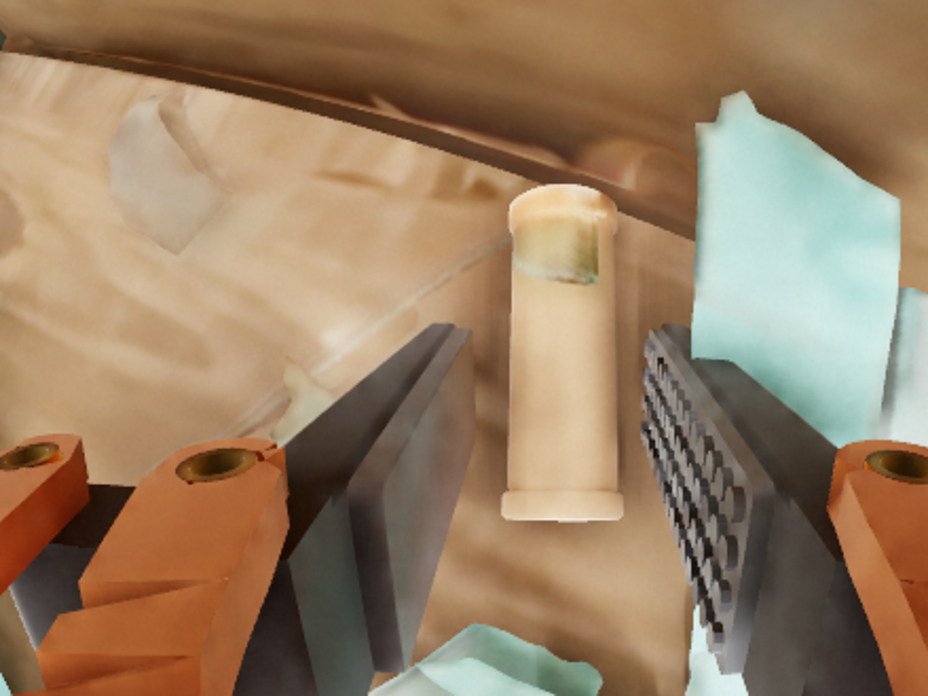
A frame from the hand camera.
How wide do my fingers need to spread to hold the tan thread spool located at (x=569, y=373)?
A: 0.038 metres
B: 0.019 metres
B
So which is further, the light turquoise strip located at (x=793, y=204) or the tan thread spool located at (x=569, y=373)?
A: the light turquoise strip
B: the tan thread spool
B
